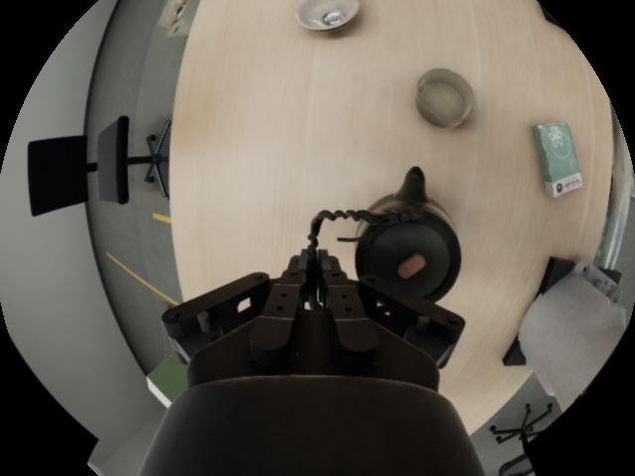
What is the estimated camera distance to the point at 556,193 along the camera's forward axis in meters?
0.14

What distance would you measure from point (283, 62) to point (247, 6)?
0.15 m

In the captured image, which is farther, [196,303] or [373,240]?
[373,240]

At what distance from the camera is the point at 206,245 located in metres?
0.33

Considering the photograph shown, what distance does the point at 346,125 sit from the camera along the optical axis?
0.22 metres

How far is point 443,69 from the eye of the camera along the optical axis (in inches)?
5.50

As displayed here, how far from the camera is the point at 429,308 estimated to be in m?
0.09

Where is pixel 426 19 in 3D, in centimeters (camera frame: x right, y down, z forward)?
(12.5, -25.2, 14.5)

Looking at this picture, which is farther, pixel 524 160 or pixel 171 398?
pixel 171 398

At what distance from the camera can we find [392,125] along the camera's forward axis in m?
0.20

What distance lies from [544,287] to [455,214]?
164 millimetres

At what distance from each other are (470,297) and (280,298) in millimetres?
248

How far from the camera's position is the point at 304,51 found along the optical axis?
203mm

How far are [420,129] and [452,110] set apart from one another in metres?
0.04

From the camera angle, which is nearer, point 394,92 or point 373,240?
point 373,240

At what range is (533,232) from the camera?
6.81 inches

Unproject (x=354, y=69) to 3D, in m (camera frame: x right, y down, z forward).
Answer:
(0.041, -0.185, 0.195)
